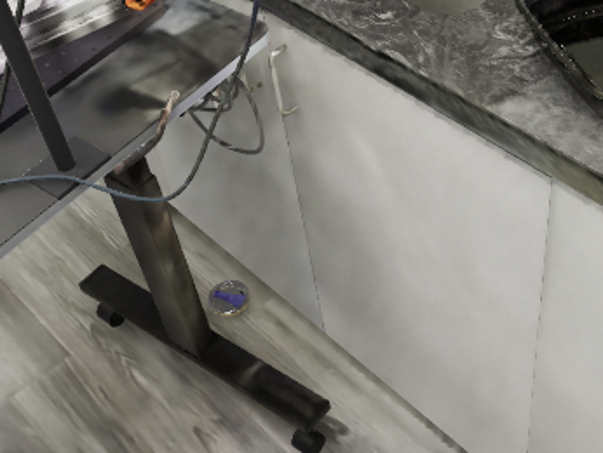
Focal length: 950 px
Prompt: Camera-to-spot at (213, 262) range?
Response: 2.09 m

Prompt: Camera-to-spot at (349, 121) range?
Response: 1.24 m

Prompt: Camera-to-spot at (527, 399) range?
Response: 1.29 m

